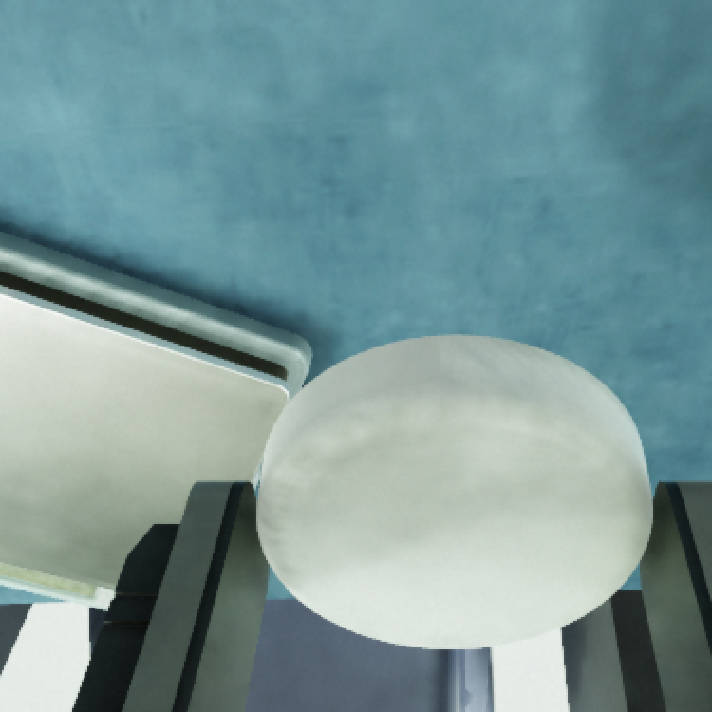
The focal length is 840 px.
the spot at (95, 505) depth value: 0.231 metres
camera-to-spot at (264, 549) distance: 0.117 metres
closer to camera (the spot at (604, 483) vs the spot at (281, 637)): the spot at (604, 483)
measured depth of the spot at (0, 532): 0.242 metres
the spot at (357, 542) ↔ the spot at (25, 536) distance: 0.160 metres
